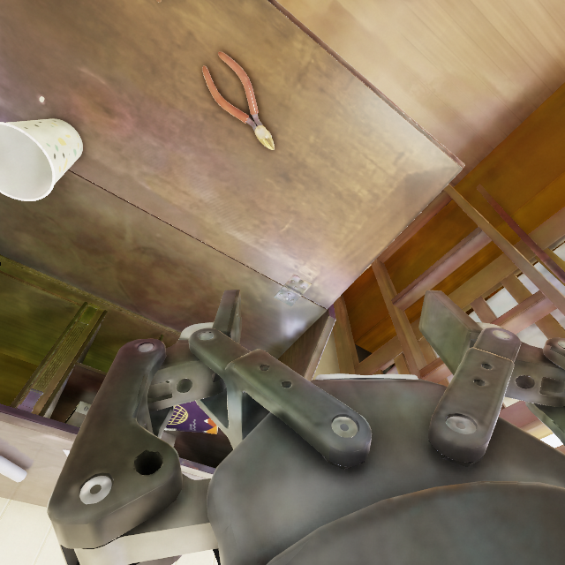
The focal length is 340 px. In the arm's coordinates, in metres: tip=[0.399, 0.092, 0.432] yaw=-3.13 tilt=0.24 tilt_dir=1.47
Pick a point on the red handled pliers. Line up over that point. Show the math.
Red handled pliers: at (252, 101)
Going straight down, the gripper lands at: (299, 124)
Offset right in the image ≈ -0.065 m
Offset up in the image ≈ 0.029 m
Image right, in the arm's axes = (cos(yaw), sin(yaw)) = (cos(-3.13), sin(-3.13)) = (-1.000, -0.012)
Image up, in the arm's axes = (-sin(yaw), cos(yaw)) = (0.012, -1.000)
Move = offset right * image right + offset up * image up = -0.065 * (-1.000, -0.012) + 0.029 * (0.012, -1.000) = (0.065, -0.028) m
New position = tip + move = (0.399, 0.092) + (0.065, -0.028) = (0.464, 0.064) m
Length of the move = sqrt(0.065^2 + (-0.028)^2) = 0.071 m
Lined up before moving (within 0.02 m)? 0.071 >= 0.02, so no
